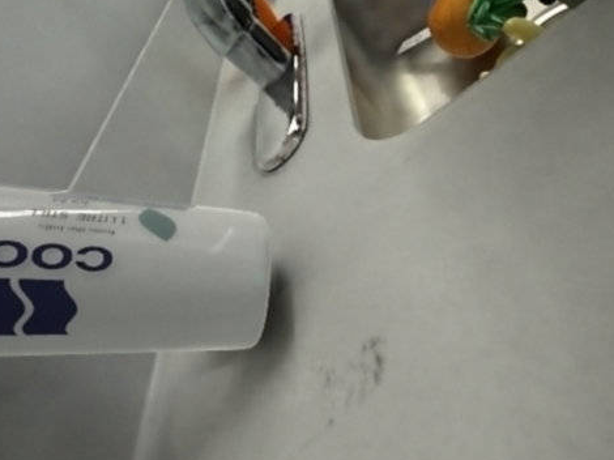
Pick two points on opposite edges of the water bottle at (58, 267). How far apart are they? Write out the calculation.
Physical size ≈ 6.9 cm
Endpoints: (58, 189), (58, 353)
Size in pixels = 353 − 189 = 164 px
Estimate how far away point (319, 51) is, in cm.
32.4
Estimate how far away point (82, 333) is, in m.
0.144
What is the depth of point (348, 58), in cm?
37.2
